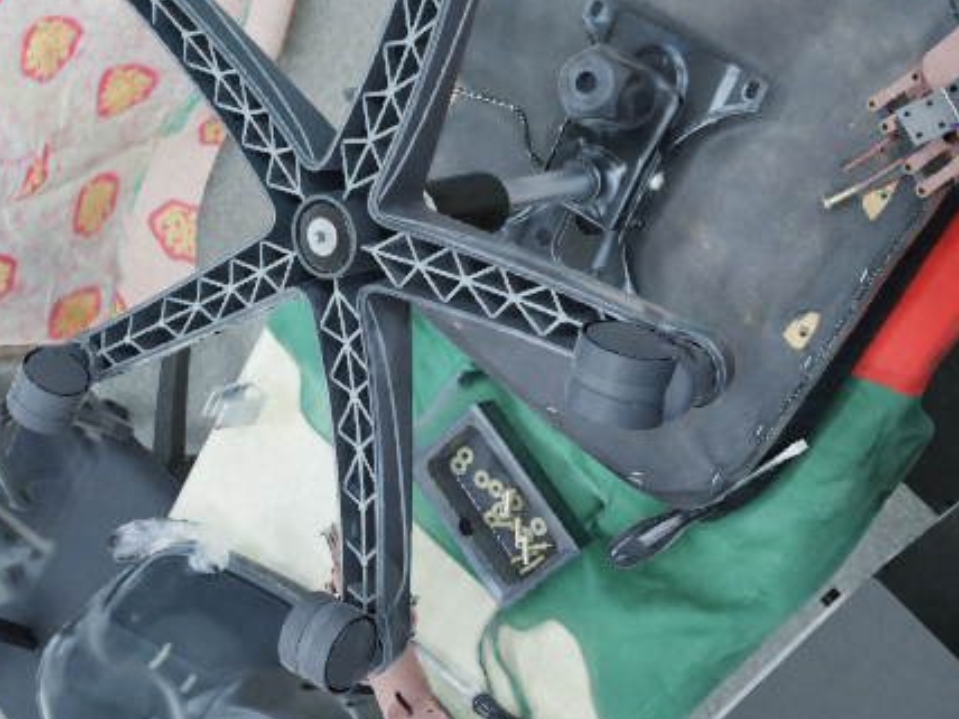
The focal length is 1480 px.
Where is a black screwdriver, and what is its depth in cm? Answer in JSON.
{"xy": [648, 543], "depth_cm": 131.5}
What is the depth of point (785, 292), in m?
1.198
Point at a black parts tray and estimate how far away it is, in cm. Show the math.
Location: (498, 574)
Endpoints: (443, 428), (548, 576)
Size in the image = √((548 - 443)² + (576 - 428)²) = 181 px
Real size ≈ 17.0 cm
Depth = focal length · real size / size in the image = 1480 · 17.0 / 181 = 139.0 cm
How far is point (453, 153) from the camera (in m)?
1.377
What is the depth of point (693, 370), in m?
0.770
